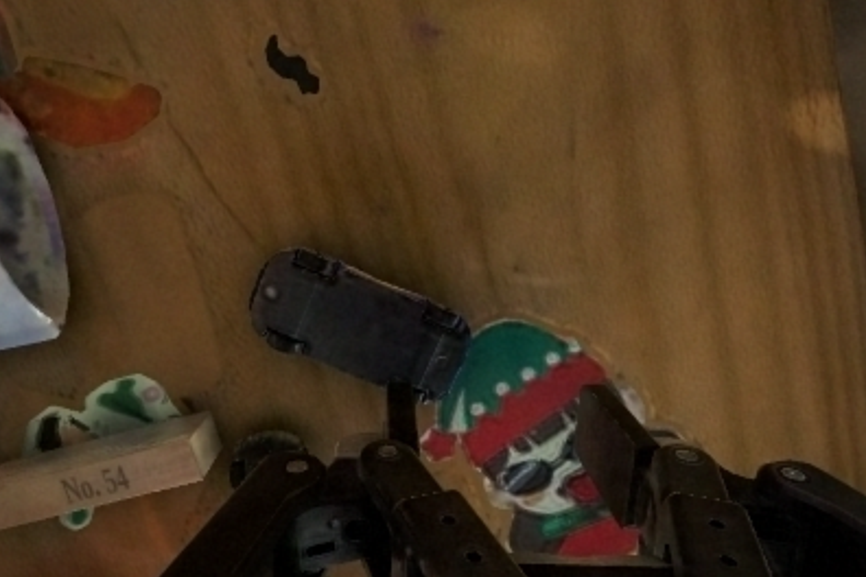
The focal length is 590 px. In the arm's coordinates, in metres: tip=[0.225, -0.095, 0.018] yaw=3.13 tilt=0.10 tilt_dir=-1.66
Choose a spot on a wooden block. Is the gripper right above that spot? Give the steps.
Wooden block: pixel (44, 475)
Going straight down, the gripper lands at: (472, 373)
Offset right in the picture ≈ -0.136 m
Offset up in the picture ≈ -0.028 m
Picture right, in the arm's axes = (cos(yaw), sin(yaw)) = (cos(3.13), sin(3.13)) = (-1.000, 0.012)
Picture up, in the arm's axes = (-sin(yaw), cos(yaw)) = (-0.012, -1.000)
Move = offset right × picture right + offset up × picture up = -0.136 × (-1.000, 0.012) + (-0.028) × (-0.012, -1.000) = (0.136, 0.026) m
Target = tip + move = (0.225, -0.095) + (0.136, 0.026) = (0.361, -0.069) m
Distance to move = √(0.136² + 0.026²) = 0.138 m
Lined up (within 0.02 m)? 0.138 ≥ 0.02, so no
